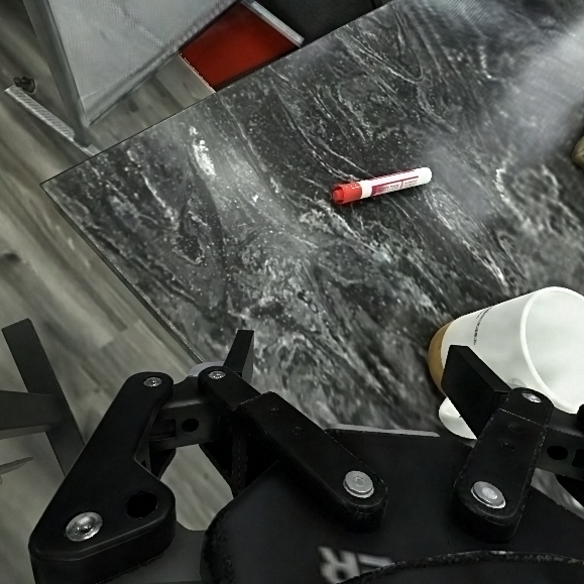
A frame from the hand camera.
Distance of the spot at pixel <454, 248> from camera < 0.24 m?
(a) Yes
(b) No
b
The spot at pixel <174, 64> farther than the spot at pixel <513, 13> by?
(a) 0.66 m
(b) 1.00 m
b
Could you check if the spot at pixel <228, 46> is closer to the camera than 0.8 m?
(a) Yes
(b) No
b
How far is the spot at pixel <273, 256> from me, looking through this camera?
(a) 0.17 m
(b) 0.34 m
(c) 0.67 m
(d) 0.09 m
b
